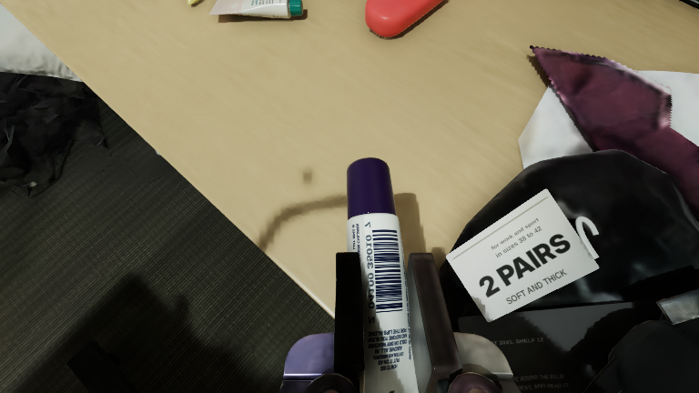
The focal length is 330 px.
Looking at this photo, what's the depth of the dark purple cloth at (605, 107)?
Roughly 199 mm from the viewpoint.
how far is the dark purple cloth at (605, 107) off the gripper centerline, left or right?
My estimate is 145 mm to the right.
